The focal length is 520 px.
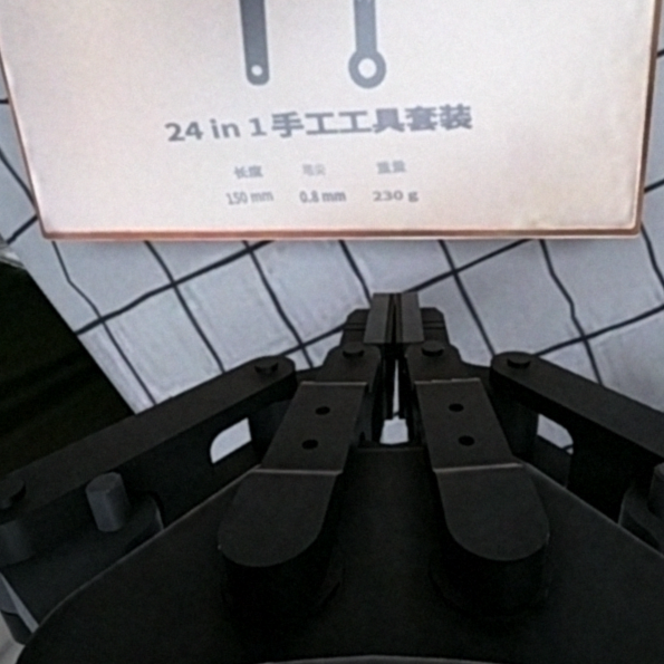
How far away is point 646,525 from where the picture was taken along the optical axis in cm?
7.3

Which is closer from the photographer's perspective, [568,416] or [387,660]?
[387,660]

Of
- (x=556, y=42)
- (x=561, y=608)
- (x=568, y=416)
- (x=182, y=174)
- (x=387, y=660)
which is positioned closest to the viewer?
(x=387, y=660)

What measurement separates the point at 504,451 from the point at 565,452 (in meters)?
0.044

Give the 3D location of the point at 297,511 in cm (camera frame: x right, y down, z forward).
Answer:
(-0.4, 2.2, 6.4)

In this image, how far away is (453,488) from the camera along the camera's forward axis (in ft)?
0.210

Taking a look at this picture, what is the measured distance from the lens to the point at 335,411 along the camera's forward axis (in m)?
0.087

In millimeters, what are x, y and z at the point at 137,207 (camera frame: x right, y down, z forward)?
(-64, -43, 186)

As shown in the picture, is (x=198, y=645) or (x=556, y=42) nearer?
(x=198, y=645)

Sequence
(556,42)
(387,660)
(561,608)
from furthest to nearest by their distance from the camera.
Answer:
(556,42), (561,608), (387,660)

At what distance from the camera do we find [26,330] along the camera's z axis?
719mm

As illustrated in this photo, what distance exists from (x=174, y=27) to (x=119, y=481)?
0.140 m

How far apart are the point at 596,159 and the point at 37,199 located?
18.6 cm

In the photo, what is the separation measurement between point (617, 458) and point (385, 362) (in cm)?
5.7

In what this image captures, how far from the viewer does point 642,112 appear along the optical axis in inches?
5.48

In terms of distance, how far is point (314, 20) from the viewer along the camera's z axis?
0.501 ft

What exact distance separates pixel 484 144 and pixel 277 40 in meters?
0.070

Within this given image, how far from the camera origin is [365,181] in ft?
0.542

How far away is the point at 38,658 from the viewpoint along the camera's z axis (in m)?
0.061

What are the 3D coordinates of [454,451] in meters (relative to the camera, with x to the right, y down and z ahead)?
(0.018, 0.018, 0.074)

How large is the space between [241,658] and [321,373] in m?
0.059

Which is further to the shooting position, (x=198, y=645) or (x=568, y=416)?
(x=568, y=416)

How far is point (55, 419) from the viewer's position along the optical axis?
1.856 feet
